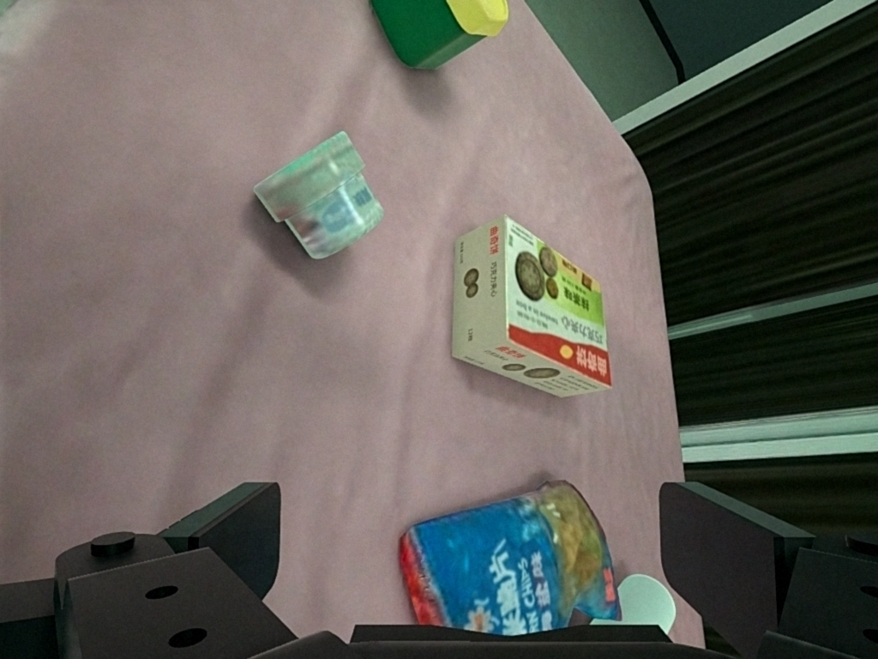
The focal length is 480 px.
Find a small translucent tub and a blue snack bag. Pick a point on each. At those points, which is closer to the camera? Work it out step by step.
Small translucent tub: at (351, 199), depth ≈ 24.0 cm
Blue snack bag: at (530, 565), depth ≈ 30.1 cm
Comparison: 24.0 < 30.1
Answer: small translucent tub
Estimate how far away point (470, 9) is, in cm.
33.0
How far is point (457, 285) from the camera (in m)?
0.359
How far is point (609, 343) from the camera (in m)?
0.546
